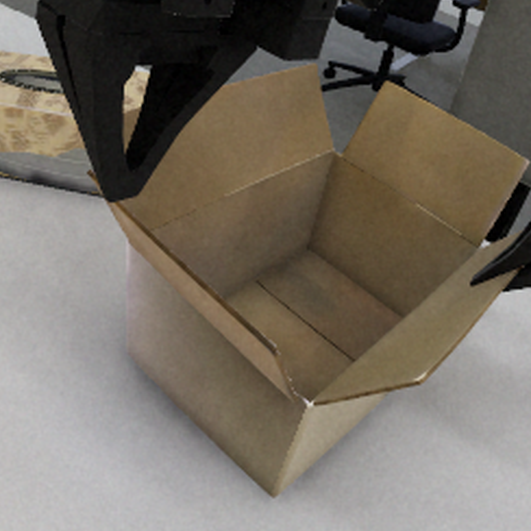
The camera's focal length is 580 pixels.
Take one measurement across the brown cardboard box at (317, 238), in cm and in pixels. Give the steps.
Actual size: about 29.9 cm
Opposite edges: (165, 394), (443, 110)
Size in the image = sqrt((443 - 165)^2 + (394 - 110)^2) = 397 px
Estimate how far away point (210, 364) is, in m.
0.328
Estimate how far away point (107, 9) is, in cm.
13.9
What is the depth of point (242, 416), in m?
0.327
